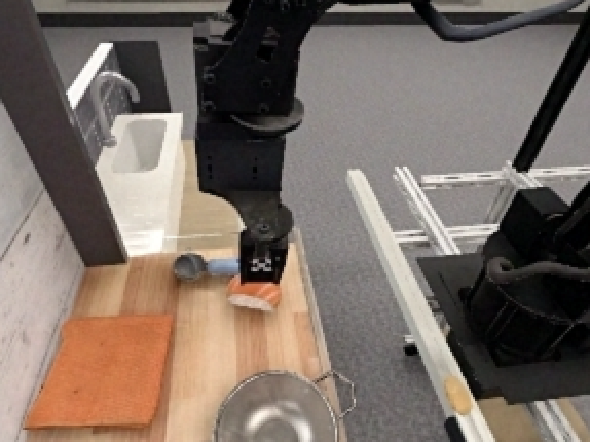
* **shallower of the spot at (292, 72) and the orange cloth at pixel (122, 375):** The spot at (292, 72)
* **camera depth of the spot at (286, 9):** 141 mm
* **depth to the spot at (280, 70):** 162 mm
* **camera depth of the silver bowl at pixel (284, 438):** 316 mm
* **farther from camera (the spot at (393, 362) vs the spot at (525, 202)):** The spot at (393, 362)
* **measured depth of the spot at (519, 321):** 333 mm
